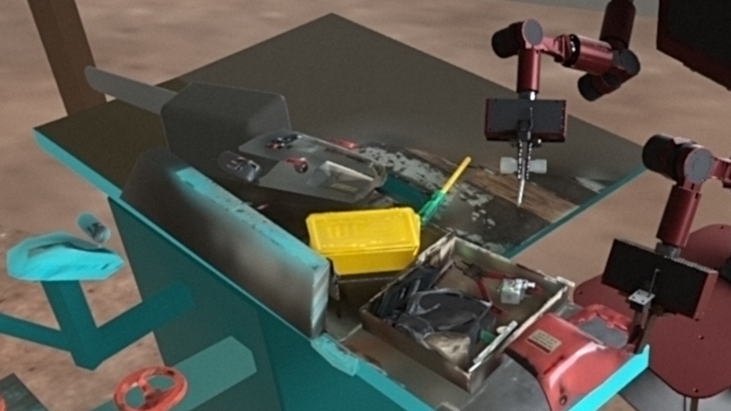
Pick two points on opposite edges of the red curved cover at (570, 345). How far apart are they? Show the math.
Physical span ~ 13.6 cm
Opposite edges: (542, 315), (605, 382)
Span in the image = sqrt((605 - 542)**2 + (382 - 315)**2) = 92 px
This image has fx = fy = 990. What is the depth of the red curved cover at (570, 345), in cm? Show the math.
Depth = focal length * physical span / span in the image = 990 * 13.6 / 92 = 146.3 cm
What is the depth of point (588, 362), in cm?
144.1
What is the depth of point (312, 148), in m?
1.934
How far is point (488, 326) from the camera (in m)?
1.656
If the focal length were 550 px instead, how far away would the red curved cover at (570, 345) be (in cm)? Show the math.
Depth = focal length * physical span / span in the image = 550 * 13.6 / 92 = 81.3 cm
